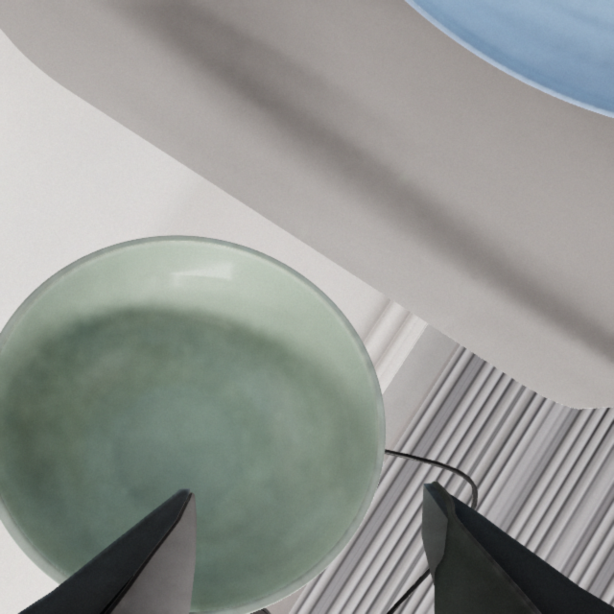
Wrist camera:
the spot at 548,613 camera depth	3 inches
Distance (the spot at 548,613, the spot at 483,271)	18 inches
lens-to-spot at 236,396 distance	11 inches
